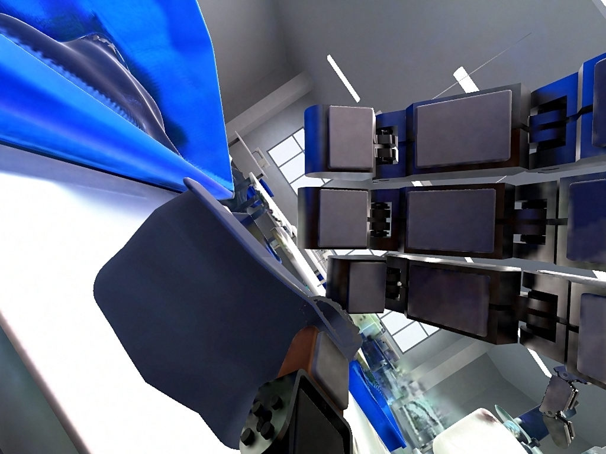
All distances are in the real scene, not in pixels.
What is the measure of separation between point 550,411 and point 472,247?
0.50 metres

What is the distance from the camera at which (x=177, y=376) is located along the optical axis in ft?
0.43

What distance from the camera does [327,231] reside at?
10.5 cm

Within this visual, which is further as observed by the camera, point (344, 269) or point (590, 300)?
point (344, 269)

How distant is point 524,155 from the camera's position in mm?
91

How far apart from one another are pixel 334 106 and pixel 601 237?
0.323 ft

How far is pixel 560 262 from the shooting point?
0.08m

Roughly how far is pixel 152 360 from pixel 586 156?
0.684 ft

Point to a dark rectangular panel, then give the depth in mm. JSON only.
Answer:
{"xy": [191, 309], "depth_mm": 138}

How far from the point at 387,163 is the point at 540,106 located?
0.06m

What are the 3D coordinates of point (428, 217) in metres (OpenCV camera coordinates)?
(0.055, -0.004, 0.103)

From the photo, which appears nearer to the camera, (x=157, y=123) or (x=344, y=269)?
(x=344, y=269)

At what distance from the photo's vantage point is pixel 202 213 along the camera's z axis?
15.3 cm

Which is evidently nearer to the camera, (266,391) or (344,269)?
(266,391)

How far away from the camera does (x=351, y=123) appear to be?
9.9cm

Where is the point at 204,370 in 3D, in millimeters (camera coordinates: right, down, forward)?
(-58, 84, 137)

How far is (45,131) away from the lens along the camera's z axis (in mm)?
183

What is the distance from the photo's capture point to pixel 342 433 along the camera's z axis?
0.303 feet
